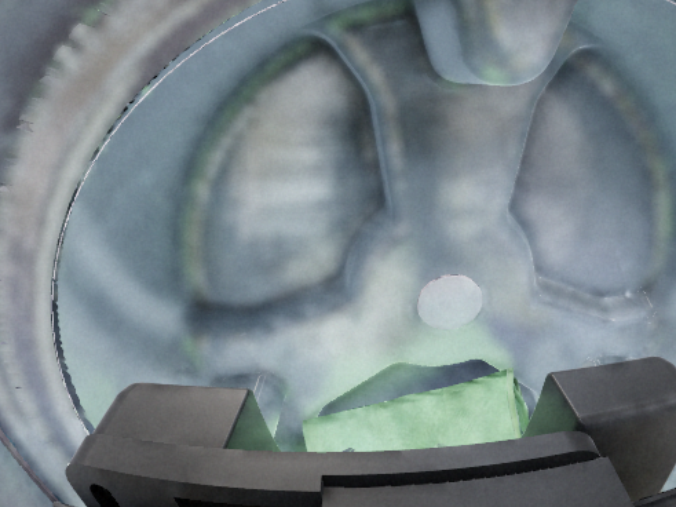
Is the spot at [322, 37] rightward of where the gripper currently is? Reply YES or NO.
NO
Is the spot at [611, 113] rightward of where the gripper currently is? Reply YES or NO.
YES
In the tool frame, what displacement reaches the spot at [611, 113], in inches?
The fingertips will meet the spot at [611, 113] after a gripper-frame move of 3.5 inches right, 4.7 inches up and 1.9 inches forward.
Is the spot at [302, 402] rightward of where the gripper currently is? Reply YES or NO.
NO
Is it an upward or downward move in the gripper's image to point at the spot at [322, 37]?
Up, in its own frame.
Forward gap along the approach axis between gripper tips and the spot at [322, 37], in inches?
Close to 1.6 inches.
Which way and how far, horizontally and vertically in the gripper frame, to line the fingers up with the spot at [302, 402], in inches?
The gripper should go 1.6 inches left and 0.5 inches down.
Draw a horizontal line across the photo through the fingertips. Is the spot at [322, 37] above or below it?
In the photo, the spot at [322, 37] is above the fingertips.
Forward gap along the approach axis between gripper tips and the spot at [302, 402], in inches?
1.7 inches more.
